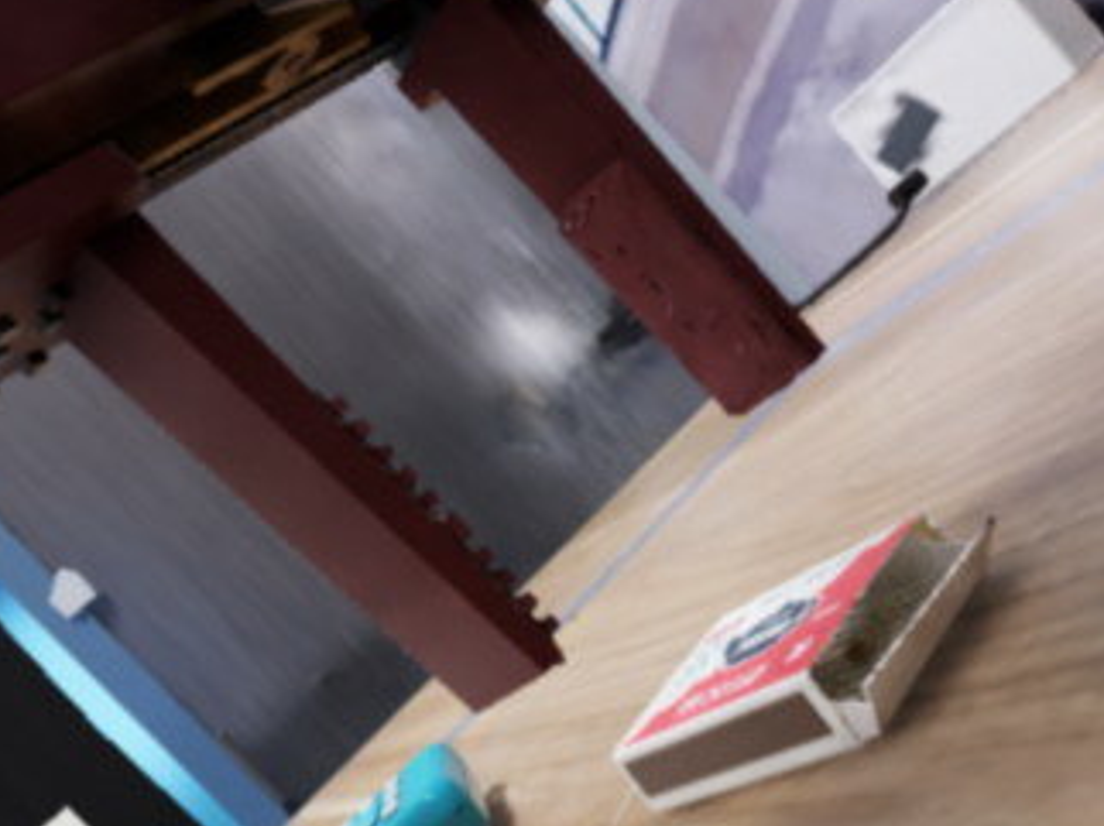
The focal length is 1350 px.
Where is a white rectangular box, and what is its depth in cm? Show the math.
Location: (948, 111)
Endpoints: (924, 27), (1010, 128)
Apparent size = sqrt((1010 - 924)^2 + (128 - 27)^2) = 133 px
Physical size: about 7.0 cm
Depth = focal length * physical size / apparent size = 1350 * 7.0 / 133 = 71.1 cm
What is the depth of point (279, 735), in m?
1.795
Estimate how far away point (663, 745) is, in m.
0.203
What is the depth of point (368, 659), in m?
1.868
